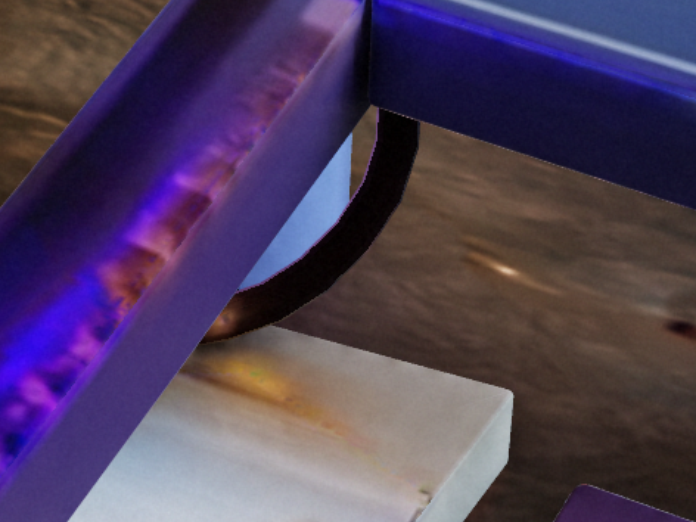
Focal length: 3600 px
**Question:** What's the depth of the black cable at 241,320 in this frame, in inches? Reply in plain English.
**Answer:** The range from the camera to the black cable at 241,320 is 19.7 inches.

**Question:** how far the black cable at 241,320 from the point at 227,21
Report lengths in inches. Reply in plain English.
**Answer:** The distance of the black cable at 241,320 from the point at 227,21 is about 2.2 inches.

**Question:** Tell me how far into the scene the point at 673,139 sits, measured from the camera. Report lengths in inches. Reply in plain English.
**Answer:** Looking through the camera, the point at 673,139 is about 17.9 inches away.

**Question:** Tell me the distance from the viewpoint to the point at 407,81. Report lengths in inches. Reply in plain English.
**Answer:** The estimated depth of the point at 407,81 from the camera is 18.5 inches.

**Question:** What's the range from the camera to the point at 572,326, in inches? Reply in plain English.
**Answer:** The point at 572,326 sits 21.0 inches from the camera.

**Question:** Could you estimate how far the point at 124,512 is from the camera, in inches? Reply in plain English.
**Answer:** From the viewpoint of this photo, the point at 124,512 is 18.9 inches away.

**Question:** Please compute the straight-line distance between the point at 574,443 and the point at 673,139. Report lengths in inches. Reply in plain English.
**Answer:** From the point at 574,443 to the point at 673,139 it is 2.8 inches.

